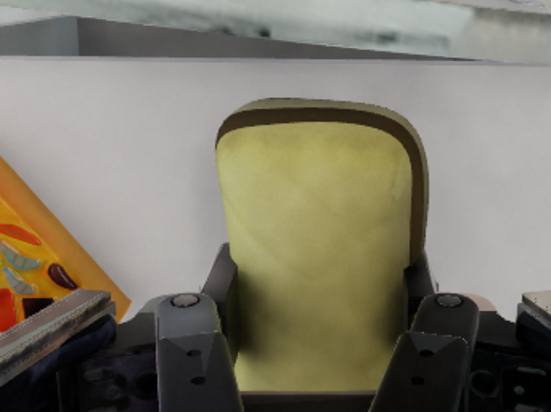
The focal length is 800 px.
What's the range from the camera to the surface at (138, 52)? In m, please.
The depth is 0.480 m.
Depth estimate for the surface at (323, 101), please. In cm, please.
Looks like 19.5 cm.
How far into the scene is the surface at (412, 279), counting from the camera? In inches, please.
Roughly 6.9 in from the viewpoint.
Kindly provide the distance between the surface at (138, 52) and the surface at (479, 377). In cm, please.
Around 36.9 cm, point to point.
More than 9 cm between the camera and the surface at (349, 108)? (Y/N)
Y.
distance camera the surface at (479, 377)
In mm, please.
I'd say 154 mm.
